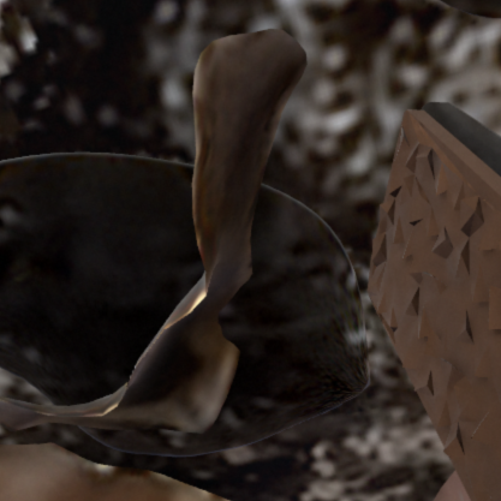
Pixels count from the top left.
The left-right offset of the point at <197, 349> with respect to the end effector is 0.2 inches right.
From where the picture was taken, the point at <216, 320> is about 4.4 inches away.
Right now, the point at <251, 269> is 1.0 inches from the gripper tips.
